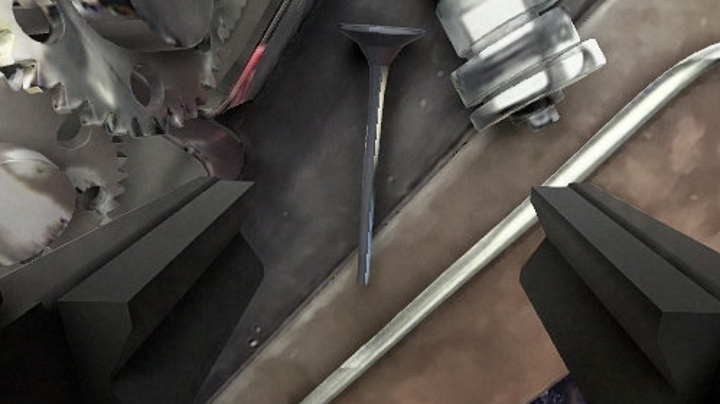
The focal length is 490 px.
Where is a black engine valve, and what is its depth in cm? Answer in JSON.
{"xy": [380, 38], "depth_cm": 14.1}
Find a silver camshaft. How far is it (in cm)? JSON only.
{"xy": [524, 68], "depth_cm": 13.3}
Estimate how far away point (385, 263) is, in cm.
19.1
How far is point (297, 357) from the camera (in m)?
0.21
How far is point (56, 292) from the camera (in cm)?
5.3
